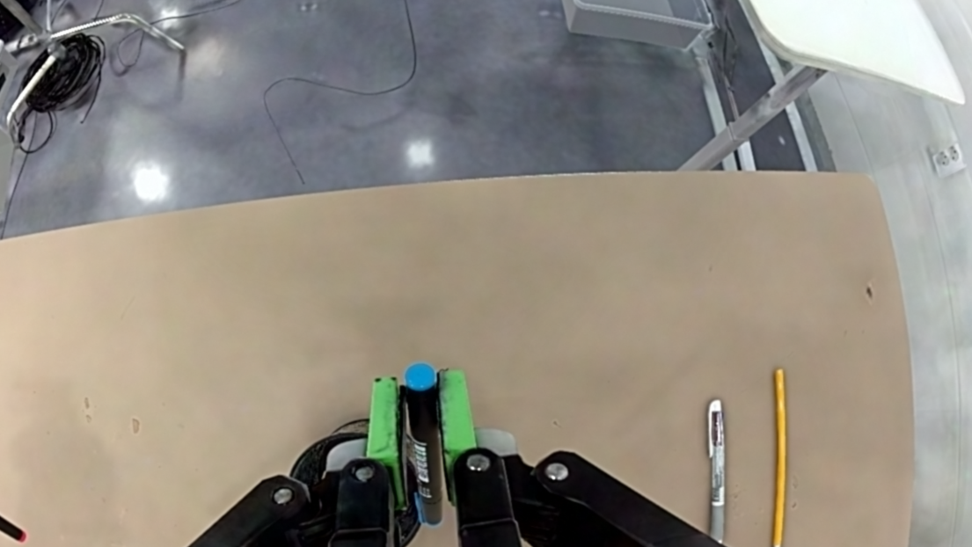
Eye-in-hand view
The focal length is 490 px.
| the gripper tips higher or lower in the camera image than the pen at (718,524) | higher |
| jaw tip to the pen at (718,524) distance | 35.9 centimeters |
